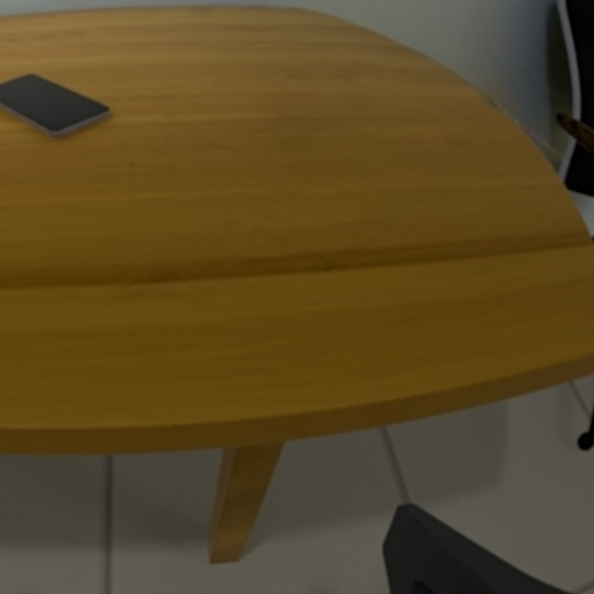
Could you figure out which of the surface at (66, 125) and the surface at (438, 530) is farther away? Tell me briefly.
The surface at (66, 125), it's more distant.
Estimate how far from the lens the surface at (446, 553) is. Tell me briefly.
77 mm, roughly.
The surface at (62, 128) from the surface at (408, 514), distance? Tell me briefly.
That's roughly 466 mm.
